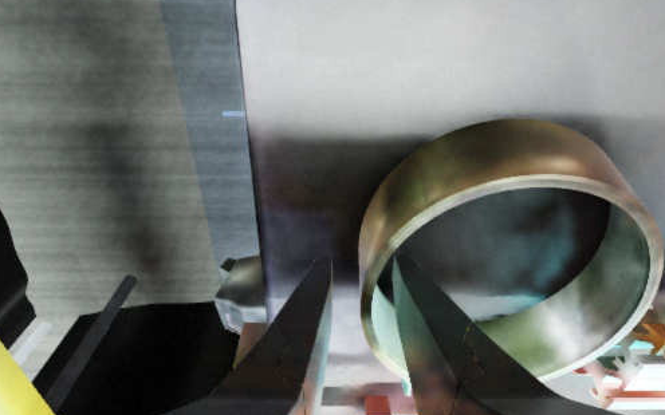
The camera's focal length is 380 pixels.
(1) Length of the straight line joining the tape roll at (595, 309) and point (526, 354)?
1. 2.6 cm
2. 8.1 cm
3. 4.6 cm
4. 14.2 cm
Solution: 1. 2.6 cm
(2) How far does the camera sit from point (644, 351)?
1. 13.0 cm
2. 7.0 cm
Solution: 1. 13.0 cm
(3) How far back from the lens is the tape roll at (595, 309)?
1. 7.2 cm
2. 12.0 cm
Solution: 2. 12.0 cm
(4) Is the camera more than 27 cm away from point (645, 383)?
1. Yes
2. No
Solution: 2. No
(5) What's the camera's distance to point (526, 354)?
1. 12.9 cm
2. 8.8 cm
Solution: 1. 12.9 cm
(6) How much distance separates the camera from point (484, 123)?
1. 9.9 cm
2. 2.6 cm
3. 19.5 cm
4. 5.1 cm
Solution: 1. 9.9 cm
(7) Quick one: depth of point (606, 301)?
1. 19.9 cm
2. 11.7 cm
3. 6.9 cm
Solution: 2. 11.7 cm
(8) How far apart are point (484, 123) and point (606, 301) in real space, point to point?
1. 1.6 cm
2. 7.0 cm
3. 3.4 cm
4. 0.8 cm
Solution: 2. 7.0 cm
